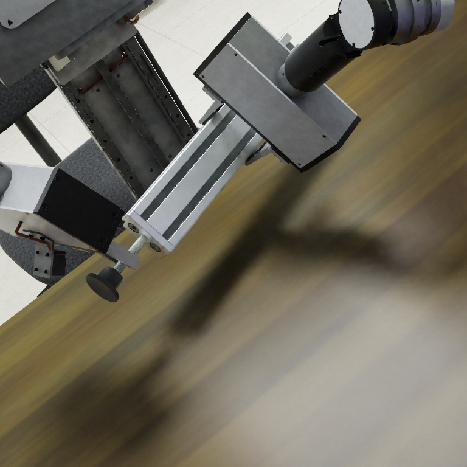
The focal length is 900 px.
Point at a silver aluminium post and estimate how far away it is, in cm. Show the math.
Position in the image: (174, 216)
Opposite edges: (170, 162), (214, 199)
Size in the image = √((214 − 170)² + (199 − 162)²) = 57 px
Actual size ≈ 6.1 cm
Depth = focal length × actual size ÷ size in the image = 900 × 6.1 ÷ 57 = 96.3 cm
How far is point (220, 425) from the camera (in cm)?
88.4
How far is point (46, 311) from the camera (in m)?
1.161
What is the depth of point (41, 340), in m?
1.118
